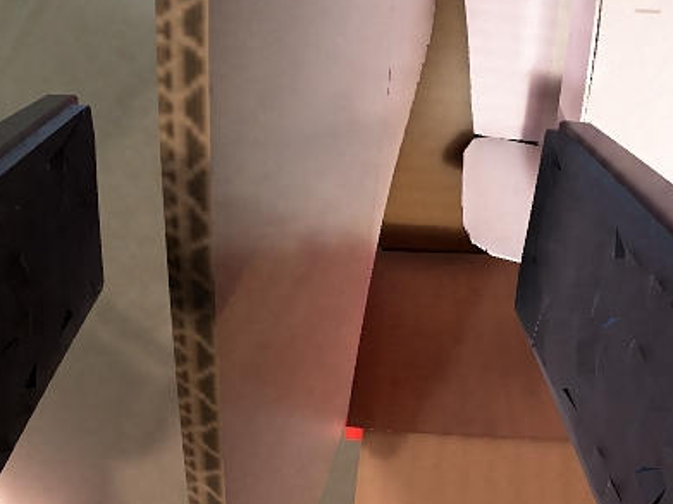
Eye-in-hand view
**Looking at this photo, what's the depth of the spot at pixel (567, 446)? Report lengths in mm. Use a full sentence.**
Seen from the camera, the spot at pixel (567, 446) lies at a depth of 197 millimeters.

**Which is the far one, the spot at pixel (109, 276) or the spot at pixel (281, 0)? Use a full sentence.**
From the camera's viewpoint, the farther of the spot at pixel (109, 276) and the spot at pixel (281, 0) is the spot at pixel (109, 276).

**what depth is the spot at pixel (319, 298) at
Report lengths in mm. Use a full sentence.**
The distance between the lens and the spot at pixel (319, 298) is 116 millimeters.

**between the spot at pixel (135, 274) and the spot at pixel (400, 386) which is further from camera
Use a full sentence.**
Between the spot at pixel (135, 274) and the spot at pixel (400, 386), the one lying at greater depth is the spot at pixel (135, 274).

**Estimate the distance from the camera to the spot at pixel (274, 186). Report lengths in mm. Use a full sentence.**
Seen from the camera, the spot at pixel (274, 186) lies at a depth of 78 millimeters.

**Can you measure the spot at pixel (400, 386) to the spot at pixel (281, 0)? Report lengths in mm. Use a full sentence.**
A string stretched from the spot at pixel (400, 386) to the spot at pixel (281, 0) would measure 169 millimeters.

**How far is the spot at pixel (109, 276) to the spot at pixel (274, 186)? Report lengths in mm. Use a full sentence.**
From the spot at pixel (109, 276) to the spot at pixel (274, 186) it is 278 millimeters.

